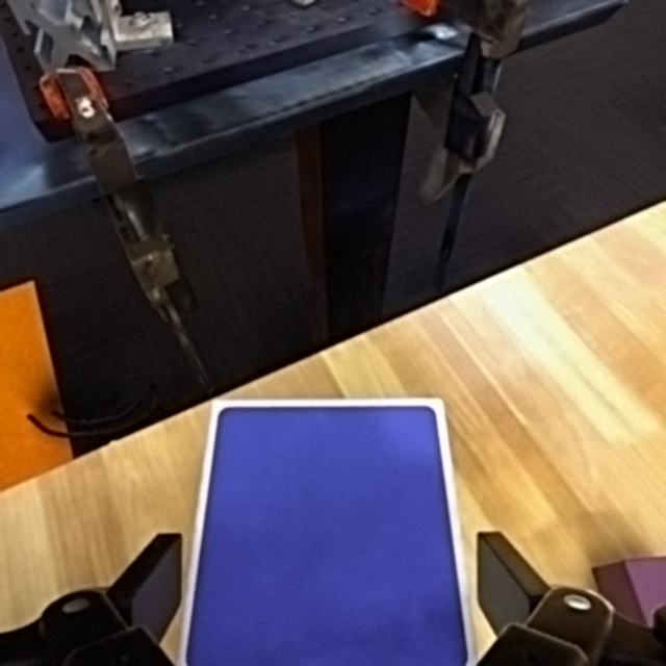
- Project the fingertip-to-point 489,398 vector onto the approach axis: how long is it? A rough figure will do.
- Roughly 3 inches.
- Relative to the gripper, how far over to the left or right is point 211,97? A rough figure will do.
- Left by 3 inches.
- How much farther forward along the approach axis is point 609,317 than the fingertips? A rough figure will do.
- Roughly 4 inches.
